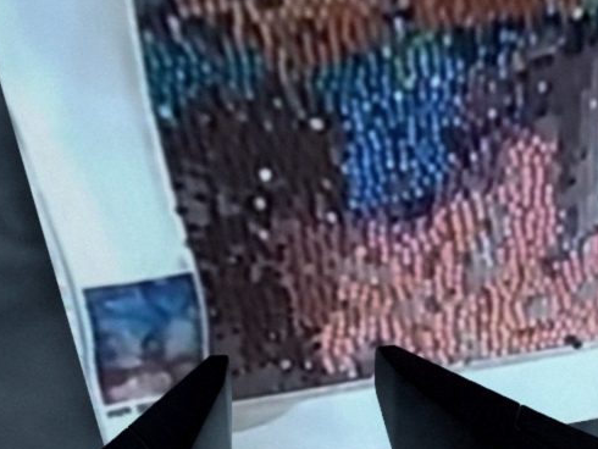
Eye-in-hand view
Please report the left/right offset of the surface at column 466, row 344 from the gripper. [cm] About 5cm to the right, I think.
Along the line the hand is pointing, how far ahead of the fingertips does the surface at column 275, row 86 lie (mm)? 30mm more.
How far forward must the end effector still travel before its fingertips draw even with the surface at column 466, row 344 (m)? About 0.03m along the axis.
